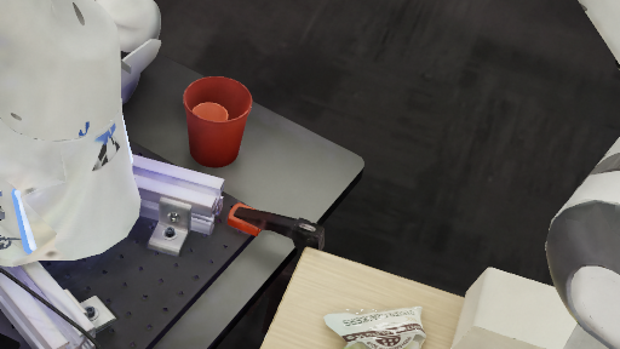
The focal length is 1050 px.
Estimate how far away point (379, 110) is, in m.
2.353
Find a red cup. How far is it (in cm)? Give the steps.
Position in the image: (213, 141)
Edge pixels: (217, 76), (217, 168)
Apparent span = 168 − 76 = 92 px
True span ≈ 10.3 cm
Depth = focal length × true span / apparent span = 1050 × 10.3 / 92 = 117.6 cm
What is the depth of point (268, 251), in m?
1.109
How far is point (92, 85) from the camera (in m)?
0.871
